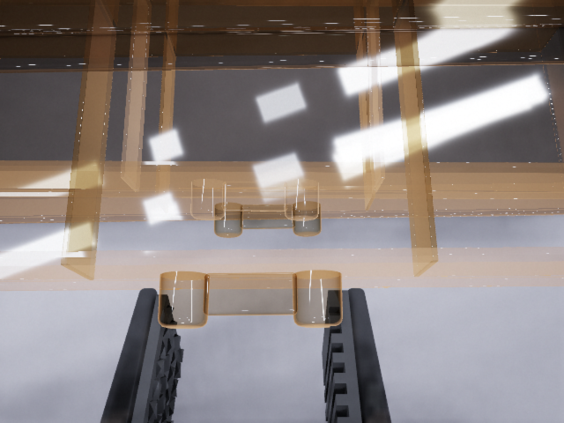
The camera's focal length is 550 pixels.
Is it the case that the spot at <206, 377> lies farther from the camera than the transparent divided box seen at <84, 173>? yes
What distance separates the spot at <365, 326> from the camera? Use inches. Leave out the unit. 4.1
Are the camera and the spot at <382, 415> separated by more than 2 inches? yes
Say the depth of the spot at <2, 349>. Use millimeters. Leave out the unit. 188
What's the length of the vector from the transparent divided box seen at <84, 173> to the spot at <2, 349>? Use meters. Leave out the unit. 0.106
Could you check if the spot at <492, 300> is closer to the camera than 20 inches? yes
